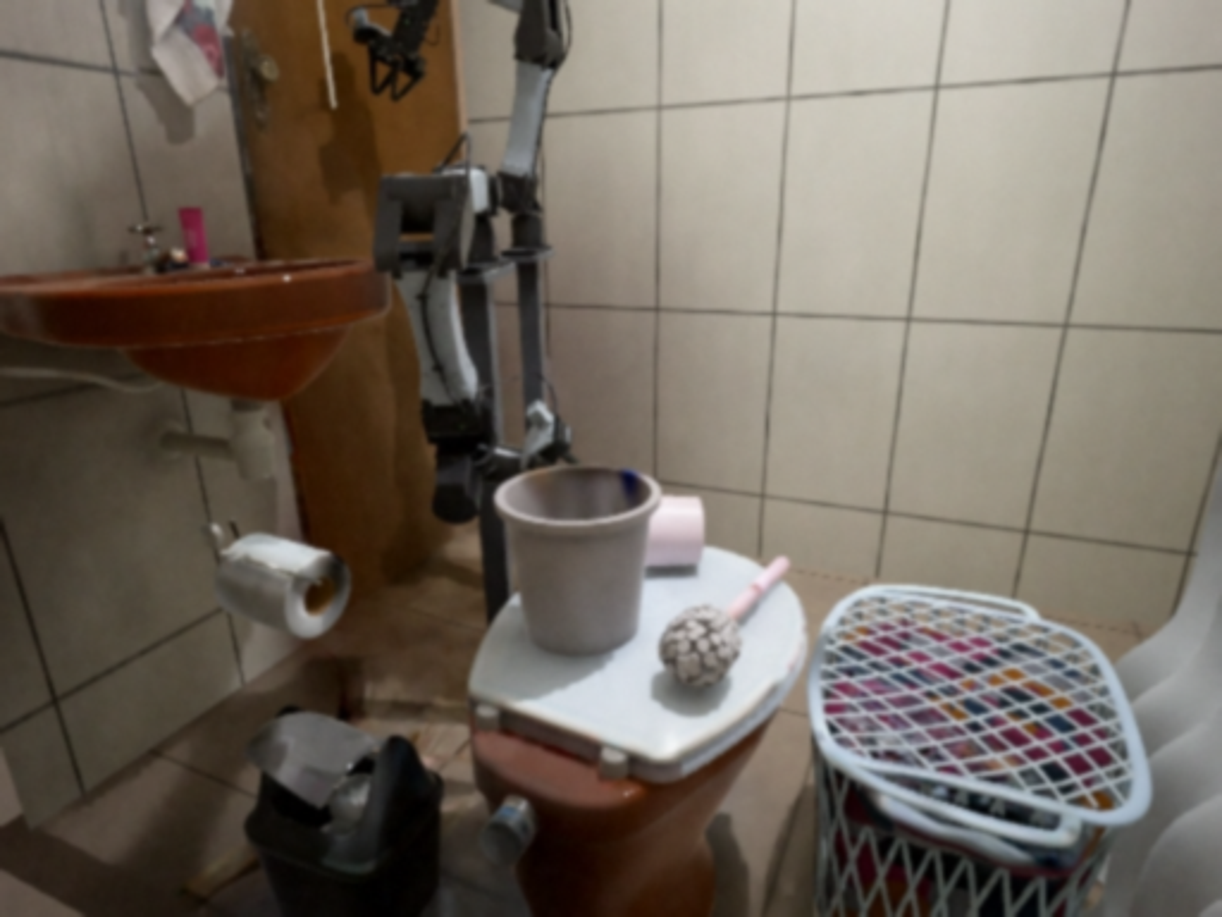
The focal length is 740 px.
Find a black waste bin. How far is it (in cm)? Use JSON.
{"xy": [313, 877], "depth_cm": 89.6}
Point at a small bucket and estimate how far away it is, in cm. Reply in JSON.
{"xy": [564, 583], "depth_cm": 78.4}
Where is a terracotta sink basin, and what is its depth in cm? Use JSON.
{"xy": [213, 314], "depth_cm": 90.0}
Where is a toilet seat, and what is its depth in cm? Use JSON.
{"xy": [764, 712], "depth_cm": 77.8}
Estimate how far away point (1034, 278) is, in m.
1.53
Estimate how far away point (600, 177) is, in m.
1.83
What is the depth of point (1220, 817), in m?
0.77
